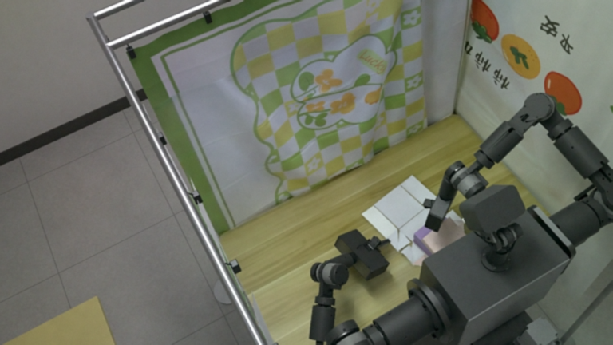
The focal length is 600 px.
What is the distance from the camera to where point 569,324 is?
2.519m

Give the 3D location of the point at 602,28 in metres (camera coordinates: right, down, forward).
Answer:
(0.708, -0.345, 1.433)

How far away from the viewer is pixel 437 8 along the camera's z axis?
1.730 meters

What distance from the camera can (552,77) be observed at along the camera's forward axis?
1674 mm

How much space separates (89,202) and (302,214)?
147.2 cm

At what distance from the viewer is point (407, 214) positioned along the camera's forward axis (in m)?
2.030

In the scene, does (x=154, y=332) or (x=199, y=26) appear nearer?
(x=199, y=26)

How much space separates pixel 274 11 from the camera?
148.3cm

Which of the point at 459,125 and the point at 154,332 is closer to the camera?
the point at 459,125

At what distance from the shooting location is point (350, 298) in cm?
188.8

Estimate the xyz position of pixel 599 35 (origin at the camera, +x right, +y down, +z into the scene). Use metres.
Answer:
(0.710, -0.332, 1.453)

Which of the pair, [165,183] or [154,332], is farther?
[165,183]

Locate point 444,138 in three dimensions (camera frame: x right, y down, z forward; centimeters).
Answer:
(50.3, -12.4, 218.8)

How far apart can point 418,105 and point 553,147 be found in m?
0.464

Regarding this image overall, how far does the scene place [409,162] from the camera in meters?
2.144

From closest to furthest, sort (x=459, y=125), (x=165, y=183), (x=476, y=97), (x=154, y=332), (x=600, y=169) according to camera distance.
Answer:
1. (x=600, y=169)
2. (x=476, y=97)
3. (x=459, y=125)
4. (x=154, y=332)
5. (x=165, y=183)

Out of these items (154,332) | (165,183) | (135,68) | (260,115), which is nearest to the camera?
(135,68)

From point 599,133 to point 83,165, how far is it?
2.521 m

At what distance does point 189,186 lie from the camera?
3054 mm

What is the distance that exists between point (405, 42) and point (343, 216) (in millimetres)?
623

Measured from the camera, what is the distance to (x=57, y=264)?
2.874 meters

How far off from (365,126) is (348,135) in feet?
0.205

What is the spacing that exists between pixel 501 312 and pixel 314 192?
0.854 metres
